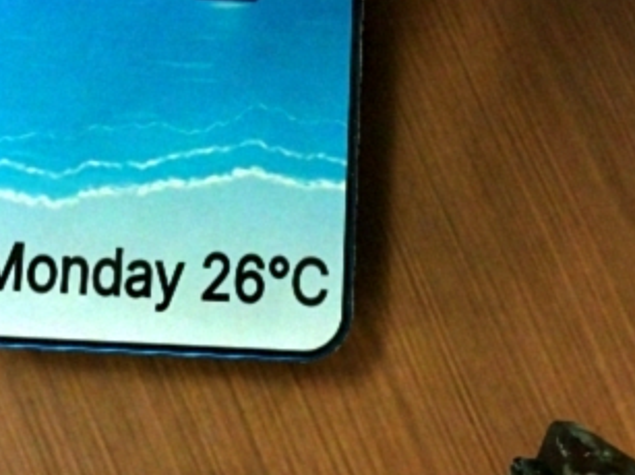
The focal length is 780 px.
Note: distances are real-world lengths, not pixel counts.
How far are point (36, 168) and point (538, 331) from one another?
10.8 cm

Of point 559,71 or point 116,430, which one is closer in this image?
point 116,430

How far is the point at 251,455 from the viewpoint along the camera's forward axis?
0.157 meters

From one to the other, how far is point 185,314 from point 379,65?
6.8 centimetres

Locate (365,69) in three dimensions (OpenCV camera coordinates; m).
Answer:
(0.010, -0.036, 0.169)

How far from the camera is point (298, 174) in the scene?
154 mm

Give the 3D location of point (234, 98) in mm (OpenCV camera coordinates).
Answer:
(-16, -28, 153)

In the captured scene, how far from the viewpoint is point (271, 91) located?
15.4 centimetres

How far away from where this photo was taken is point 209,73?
153mm

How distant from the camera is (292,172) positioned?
15.3 centimetres

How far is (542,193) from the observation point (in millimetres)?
173

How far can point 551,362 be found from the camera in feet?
0.557

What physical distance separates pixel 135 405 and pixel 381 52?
0.090 meters

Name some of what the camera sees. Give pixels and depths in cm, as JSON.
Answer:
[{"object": "blue screen phone", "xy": [193, 34], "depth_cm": 15.3}]

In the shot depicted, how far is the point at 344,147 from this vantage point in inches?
6.12

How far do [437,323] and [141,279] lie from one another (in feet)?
0.204

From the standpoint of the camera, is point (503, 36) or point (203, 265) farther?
point (503, 36)
